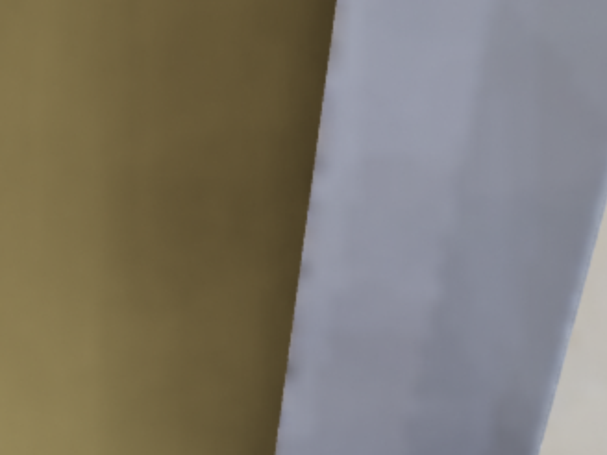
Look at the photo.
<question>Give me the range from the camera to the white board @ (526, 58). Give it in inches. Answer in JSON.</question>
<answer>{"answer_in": 2.4}</answer>
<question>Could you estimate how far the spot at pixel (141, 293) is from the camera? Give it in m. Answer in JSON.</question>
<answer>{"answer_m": 0.116}</answer>
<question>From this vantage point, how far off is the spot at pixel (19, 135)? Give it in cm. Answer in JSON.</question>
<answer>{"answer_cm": 11.3}</answer>
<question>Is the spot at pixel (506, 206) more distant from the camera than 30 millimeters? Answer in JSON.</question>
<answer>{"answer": true}</answer>
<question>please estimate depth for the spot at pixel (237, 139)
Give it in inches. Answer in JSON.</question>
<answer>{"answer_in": 4.3}</answer>
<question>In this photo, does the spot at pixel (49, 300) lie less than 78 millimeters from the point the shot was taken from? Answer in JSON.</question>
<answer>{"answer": false}</answer>
